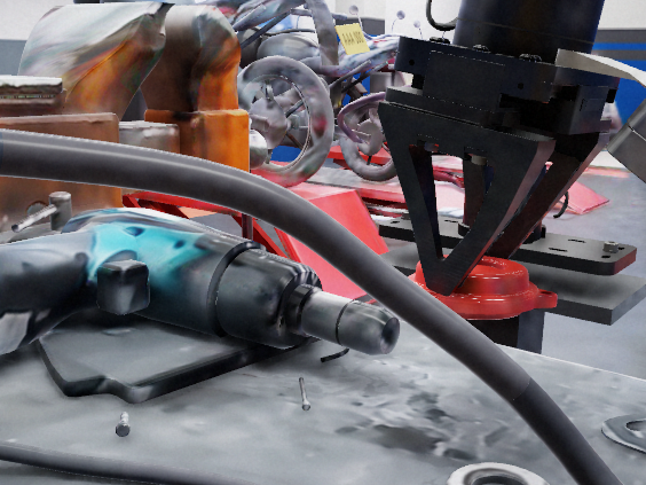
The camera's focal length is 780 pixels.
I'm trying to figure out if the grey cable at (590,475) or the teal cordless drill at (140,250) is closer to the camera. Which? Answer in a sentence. It's the grey cable.
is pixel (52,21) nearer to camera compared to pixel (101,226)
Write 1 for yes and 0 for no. 0
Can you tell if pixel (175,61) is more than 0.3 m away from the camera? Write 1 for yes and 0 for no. 1
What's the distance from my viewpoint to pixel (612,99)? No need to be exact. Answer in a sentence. That's 0.35 m.
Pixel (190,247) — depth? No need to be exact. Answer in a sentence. The camera is 0.46 m from pixel (190,247).
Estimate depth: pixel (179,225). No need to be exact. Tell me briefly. 0.48 m from the camera.
